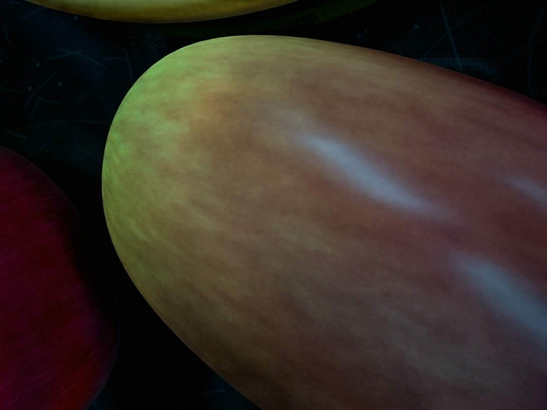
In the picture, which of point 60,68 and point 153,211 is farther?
point 60,68

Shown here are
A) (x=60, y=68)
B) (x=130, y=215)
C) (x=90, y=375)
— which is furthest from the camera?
(x=60, y=68)

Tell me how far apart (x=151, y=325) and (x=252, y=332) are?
6.9 centimetres

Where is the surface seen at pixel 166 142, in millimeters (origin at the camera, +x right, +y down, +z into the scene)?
(-15, -9, 94)

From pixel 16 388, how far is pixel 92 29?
81mm

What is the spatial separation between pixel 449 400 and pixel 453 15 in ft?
0.27

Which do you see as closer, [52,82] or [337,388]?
[337,388]

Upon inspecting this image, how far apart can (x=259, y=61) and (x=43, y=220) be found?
5.6cm

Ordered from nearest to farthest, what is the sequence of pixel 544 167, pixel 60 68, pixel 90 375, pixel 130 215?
pixel 544 167, pixel 130 215, pixel 90 375, pixel 60 68

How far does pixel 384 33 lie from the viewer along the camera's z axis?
0.450 feet

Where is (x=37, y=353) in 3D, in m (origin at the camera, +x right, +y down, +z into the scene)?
(-0.039, 0.024, 0.109)

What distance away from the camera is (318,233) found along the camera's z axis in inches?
3.32

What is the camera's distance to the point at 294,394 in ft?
0.32

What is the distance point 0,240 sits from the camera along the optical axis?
0.361 feet

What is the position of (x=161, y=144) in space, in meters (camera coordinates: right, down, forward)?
(-0.016, -0.009, 0.095)

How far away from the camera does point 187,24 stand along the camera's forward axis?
0.14m

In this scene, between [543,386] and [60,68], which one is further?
[60,68]

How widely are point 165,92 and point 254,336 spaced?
0.125 feet

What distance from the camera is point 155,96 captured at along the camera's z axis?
9.7 cm

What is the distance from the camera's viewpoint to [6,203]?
0.12 m

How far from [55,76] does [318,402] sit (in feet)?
0.32

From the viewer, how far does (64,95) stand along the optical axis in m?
0.15

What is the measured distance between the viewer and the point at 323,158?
83mm
